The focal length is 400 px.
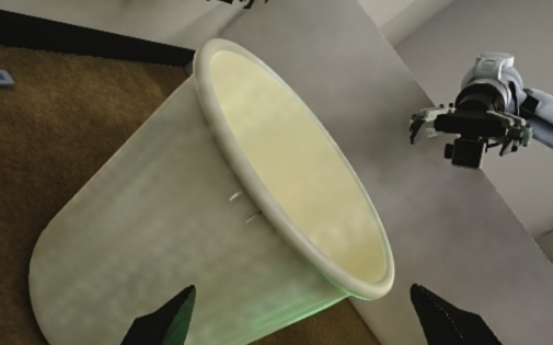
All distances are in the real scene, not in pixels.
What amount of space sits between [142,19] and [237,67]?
36.3cm

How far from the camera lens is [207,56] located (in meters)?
0.293

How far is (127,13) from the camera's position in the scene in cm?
62.9

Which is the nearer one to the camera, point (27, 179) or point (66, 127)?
point (27, 179)

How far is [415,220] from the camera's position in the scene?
2.763ft

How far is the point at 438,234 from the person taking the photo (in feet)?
2.738

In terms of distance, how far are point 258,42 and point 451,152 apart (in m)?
0.485

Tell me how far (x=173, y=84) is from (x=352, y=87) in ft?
1.236

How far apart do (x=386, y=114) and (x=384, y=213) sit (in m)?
0.212

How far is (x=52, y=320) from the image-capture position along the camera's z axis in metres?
0.344

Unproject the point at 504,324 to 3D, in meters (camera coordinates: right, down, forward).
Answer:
(0.478, 0.317, 0.833)

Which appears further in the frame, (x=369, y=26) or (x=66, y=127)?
(x=369, y=26)

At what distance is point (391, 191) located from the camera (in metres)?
0.844

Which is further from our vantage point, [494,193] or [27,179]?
[494,193]

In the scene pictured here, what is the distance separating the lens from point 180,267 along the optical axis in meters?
0.283

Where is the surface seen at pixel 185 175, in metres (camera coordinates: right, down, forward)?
(-0.061, 0.002, 0.272)

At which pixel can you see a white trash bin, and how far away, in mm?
(233, 154), 240 mm

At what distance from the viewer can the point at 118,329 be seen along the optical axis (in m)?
0.321
